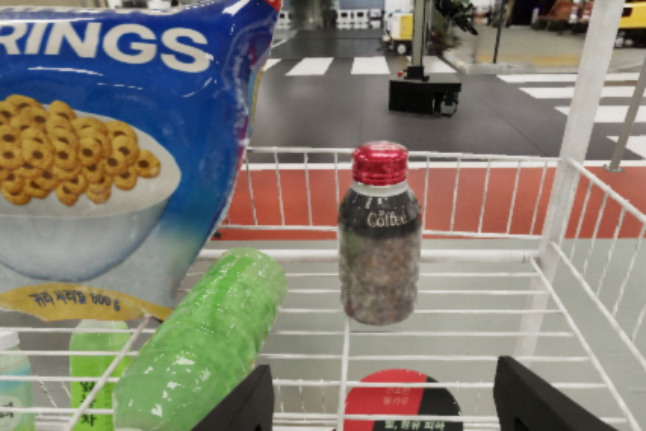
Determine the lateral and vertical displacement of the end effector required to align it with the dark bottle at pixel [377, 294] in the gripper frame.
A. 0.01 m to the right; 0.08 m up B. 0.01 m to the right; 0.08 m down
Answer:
B
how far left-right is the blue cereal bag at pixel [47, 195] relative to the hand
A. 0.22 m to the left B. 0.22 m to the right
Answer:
A
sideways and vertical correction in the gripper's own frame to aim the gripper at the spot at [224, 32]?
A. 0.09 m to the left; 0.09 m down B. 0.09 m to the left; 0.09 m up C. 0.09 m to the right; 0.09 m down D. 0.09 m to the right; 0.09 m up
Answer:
B
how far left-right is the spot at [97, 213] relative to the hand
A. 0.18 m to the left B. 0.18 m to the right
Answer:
A
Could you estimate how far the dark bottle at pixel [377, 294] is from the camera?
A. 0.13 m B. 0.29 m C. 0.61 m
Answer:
B
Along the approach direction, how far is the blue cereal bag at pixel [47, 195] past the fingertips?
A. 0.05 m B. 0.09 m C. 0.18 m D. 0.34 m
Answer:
C
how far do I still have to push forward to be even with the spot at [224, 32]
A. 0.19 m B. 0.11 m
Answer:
A
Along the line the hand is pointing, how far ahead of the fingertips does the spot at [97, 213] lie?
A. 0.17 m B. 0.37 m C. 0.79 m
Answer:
A
